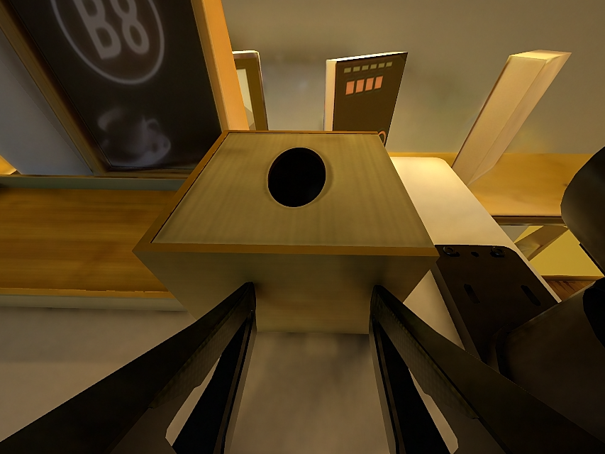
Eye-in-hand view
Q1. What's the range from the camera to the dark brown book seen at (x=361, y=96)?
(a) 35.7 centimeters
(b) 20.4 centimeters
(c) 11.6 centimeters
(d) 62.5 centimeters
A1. (a) 35.7 centimeters

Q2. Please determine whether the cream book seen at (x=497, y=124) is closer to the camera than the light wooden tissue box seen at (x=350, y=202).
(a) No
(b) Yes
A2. (a) No

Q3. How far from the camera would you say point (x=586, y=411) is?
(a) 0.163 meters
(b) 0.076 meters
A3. (b) 0.076 meters

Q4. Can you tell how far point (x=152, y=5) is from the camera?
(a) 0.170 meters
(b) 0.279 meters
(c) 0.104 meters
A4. (a) 0.170 meters

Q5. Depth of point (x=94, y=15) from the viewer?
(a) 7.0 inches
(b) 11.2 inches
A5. (a) 7.0 inches

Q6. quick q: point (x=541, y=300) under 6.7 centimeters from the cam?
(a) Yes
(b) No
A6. (b) No

